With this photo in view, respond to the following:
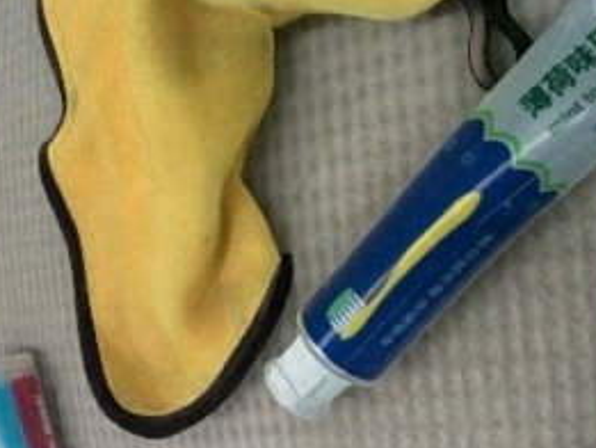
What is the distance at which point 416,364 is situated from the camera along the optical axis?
262mm

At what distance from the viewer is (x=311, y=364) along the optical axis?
24.9 centimetres

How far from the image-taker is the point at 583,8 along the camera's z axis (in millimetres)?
201

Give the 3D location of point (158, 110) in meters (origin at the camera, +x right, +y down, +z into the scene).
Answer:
(-0.047, -0.037, 0.233)

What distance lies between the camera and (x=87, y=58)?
319mm

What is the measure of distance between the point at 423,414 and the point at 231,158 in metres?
0.119

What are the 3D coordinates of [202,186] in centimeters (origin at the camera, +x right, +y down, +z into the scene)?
(-3.5, -1.3, 25.6)

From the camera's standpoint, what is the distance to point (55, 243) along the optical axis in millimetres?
373

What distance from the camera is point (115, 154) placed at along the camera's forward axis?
31.6 centimetres

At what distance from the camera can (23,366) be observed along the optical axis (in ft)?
1.210

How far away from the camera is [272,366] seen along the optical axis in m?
0.258

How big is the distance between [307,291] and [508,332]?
0.084 metres

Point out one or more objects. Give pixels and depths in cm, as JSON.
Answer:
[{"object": "yellow cloth", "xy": [176, 284], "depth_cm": 27.6}, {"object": "toothpaste tube", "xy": [594, 53], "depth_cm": 19.7}]
